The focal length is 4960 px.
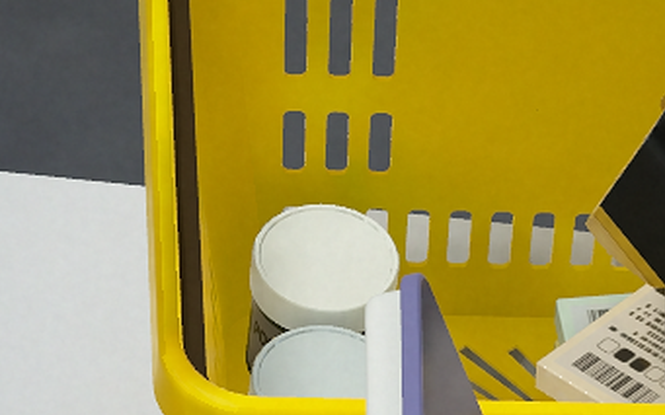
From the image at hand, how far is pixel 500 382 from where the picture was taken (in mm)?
1871

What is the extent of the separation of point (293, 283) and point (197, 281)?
0.203 meters

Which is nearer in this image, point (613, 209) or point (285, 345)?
point (613, 209)

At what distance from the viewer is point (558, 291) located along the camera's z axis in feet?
6.197

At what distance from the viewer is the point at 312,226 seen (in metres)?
1.836

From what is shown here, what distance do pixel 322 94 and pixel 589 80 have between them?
99 millimetres

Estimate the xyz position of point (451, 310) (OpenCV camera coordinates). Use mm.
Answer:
(45, 39, 1891)

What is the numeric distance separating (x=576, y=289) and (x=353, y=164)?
105mm

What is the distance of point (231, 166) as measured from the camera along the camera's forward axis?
184.2 centimetres

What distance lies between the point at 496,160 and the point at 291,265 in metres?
0.090

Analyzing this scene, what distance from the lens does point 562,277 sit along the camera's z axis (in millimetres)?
1885

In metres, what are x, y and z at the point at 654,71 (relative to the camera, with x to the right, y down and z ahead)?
(0.119, -0.050, 1.832)

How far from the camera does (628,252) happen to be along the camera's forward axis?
1627 millimetres

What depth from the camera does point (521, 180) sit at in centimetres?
185.7

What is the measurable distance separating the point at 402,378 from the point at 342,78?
399mm

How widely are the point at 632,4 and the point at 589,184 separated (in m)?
0.081

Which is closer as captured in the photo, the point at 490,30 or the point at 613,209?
the point at 613,209

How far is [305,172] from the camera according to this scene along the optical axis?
1.848m

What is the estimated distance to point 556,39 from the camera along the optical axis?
1.821 metres

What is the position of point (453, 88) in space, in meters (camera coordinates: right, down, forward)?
(0.045, -0.044, 1.830)
